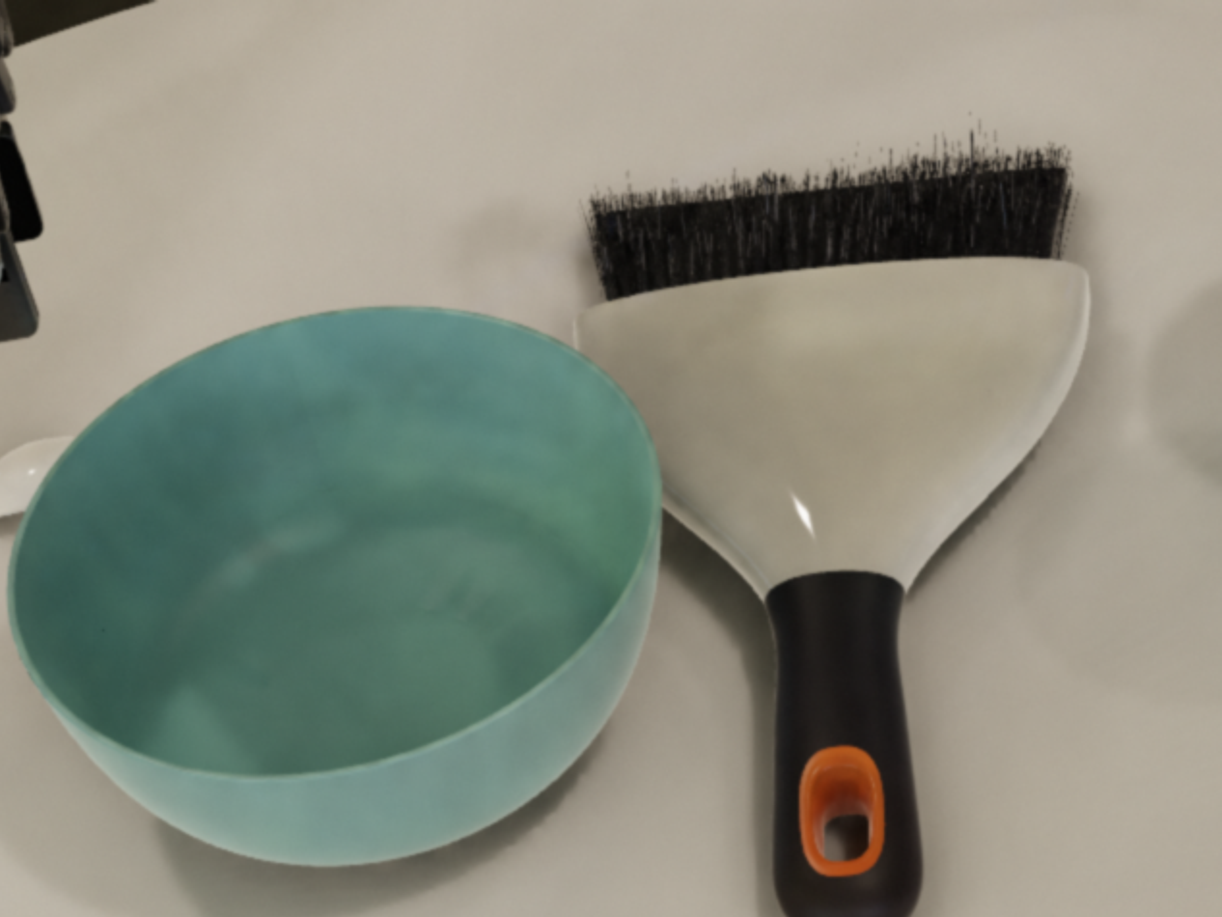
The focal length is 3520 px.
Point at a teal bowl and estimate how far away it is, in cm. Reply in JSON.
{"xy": [228, 643], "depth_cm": 96.7}
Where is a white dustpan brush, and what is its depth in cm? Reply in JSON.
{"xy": [821, 427], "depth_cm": 94.7}
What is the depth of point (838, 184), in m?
1.073
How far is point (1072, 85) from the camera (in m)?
1.088
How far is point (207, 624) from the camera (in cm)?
97.0
